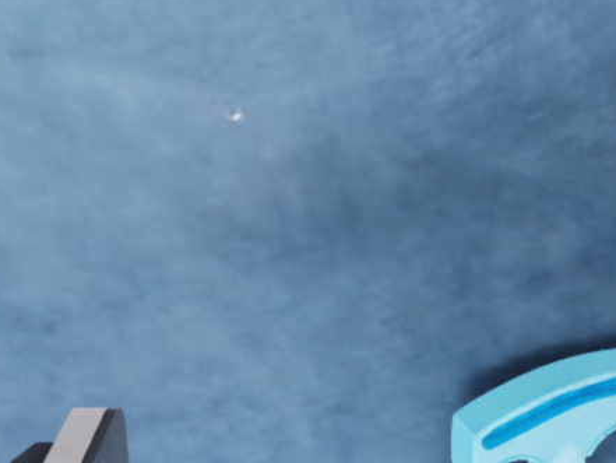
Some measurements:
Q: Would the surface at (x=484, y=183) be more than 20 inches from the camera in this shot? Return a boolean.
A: False
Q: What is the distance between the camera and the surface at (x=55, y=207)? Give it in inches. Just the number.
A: 8.6
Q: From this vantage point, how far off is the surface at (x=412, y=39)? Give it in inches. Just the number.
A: 8.6
